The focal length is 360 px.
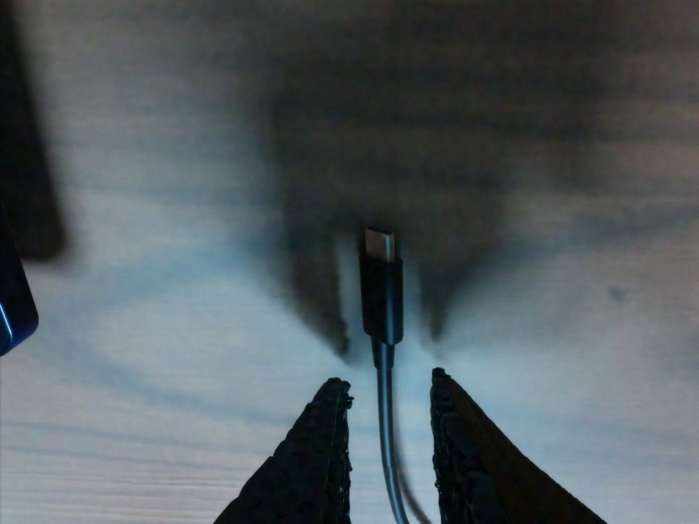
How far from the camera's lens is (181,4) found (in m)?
0.072

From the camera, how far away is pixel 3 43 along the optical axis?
2.99 inches

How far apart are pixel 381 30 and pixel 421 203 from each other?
37mm

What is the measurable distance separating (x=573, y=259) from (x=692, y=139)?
34 mm

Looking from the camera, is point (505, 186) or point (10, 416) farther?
point (10, 416)

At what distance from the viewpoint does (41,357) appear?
0.113 metres

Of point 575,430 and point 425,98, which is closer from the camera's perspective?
point 425,98

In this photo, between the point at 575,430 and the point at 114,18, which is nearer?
the point at 114,18

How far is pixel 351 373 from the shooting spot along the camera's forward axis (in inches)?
4.36

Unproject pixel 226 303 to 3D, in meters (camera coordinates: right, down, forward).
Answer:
(-0.034, 0.012, 0.102)

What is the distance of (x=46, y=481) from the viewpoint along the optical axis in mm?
139

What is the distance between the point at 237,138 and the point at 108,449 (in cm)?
12.2

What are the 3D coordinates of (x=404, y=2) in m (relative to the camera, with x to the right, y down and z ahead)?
(0.011, -0.050, 0.070)

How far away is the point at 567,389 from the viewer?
0.110 m

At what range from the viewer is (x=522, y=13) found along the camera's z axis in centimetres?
7.0

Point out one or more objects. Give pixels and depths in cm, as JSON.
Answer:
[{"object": "black cable", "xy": [390, 459], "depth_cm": 10.9}, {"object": "cable plug", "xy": [374, 302], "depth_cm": 9.0}]

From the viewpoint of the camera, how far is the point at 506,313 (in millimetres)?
100

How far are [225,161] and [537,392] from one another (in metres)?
0.110
